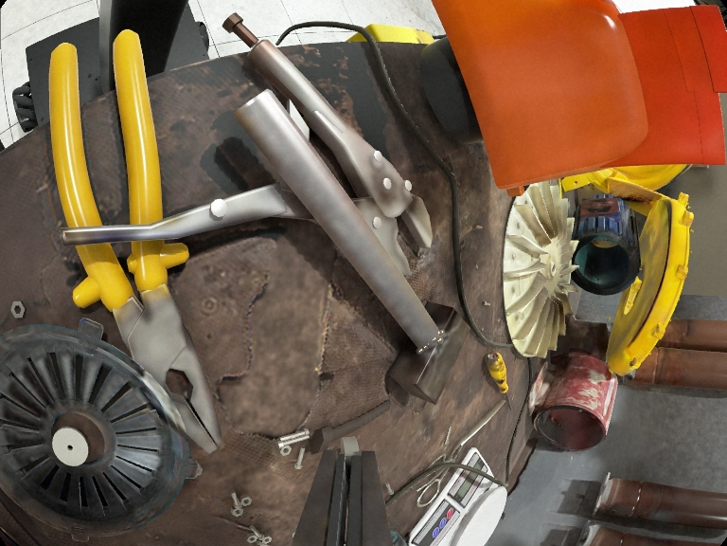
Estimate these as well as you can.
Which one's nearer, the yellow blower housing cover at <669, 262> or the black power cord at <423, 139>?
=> The black power cord.
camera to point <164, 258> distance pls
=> 4.4 in.
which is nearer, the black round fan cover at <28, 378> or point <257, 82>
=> The black round fan cover at <28, 378>.
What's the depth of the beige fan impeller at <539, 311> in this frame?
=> 14.4 in.
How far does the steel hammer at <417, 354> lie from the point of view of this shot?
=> 8.4 in.
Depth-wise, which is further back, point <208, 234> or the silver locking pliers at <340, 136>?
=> The silver locking pliers at <340, 136>.
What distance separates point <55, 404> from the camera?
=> 3.1 in.
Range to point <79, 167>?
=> 3.2 in.
